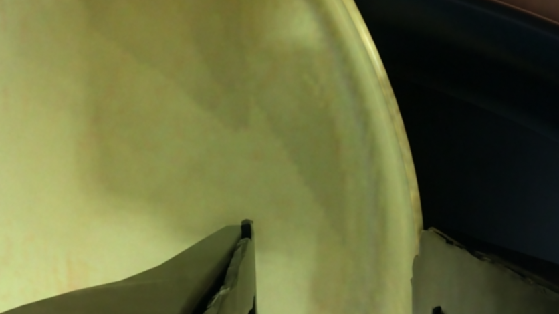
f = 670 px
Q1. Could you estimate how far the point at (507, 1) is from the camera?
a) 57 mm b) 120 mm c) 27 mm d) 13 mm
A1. b

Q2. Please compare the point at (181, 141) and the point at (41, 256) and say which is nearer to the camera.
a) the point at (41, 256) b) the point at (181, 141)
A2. b

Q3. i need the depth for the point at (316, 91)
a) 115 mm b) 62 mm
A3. a

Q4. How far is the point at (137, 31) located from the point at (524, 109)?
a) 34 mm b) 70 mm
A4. b

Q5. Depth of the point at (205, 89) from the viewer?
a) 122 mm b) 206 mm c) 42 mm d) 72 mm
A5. a

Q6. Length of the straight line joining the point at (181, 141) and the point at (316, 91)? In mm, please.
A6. 29 mm.

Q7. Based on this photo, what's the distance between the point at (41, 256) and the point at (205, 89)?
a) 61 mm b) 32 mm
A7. a

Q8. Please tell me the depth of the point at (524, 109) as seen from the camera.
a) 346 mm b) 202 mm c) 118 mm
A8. c

